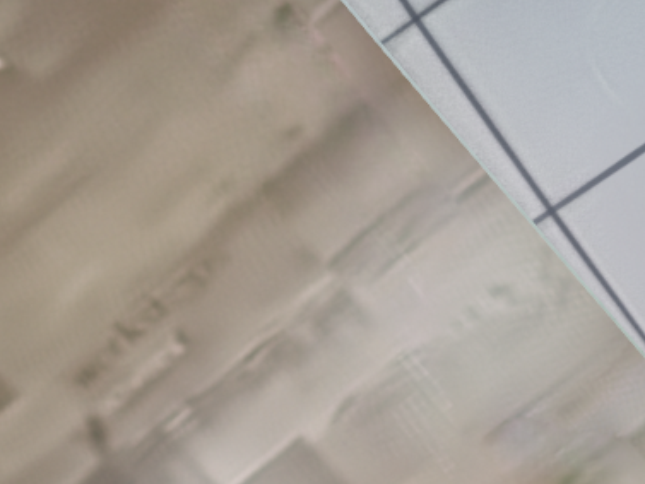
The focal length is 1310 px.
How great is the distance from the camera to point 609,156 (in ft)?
1.217

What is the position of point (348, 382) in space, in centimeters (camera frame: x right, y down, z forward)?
(2.4, 12.9, 120.4)

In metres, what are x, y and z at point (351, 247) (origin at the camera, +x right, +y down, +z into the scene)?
(0.026, 0.004, 1.168)

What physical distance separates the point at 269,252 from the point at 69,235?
18.0cm

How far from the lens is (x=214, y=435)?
122.1cm

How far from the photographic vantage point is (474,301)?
1182 millimetres

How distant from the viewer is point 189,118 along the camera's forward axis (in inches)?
44.77

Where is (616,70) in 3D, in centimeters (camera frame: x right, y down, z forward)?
(8.2, -4.8, 36.4)

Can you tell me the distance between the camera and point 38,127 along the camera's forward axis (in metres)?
1.140

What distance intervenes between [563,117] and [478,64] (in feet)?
0.094

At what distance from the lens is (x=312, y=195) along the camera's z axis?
115.5 centimetres

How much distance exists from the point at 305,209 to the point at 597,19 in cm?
80.4

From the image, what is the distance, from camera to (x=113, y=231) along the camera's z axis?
1166 millimetres

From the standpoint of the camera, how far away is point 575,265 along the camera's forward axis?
0.380 metres

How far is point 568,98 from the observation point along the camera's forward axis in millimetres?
367
